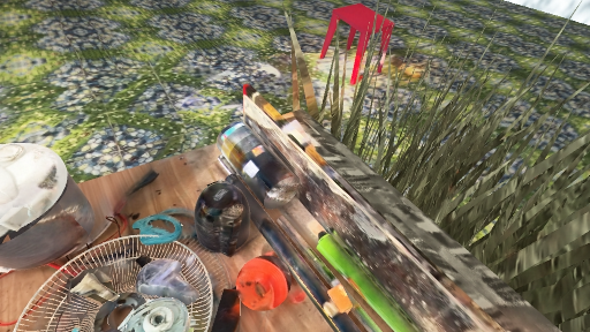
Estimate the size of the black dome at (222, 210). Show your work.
True size ≈ 17.7 cm
Endpoints: (222, 178), (222, 253)
Apparent size = 253 - 178 = 75 px
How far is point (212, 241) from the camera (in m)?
0.670
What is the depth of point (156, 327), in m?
0.537
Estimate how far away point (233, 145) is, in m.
0.826
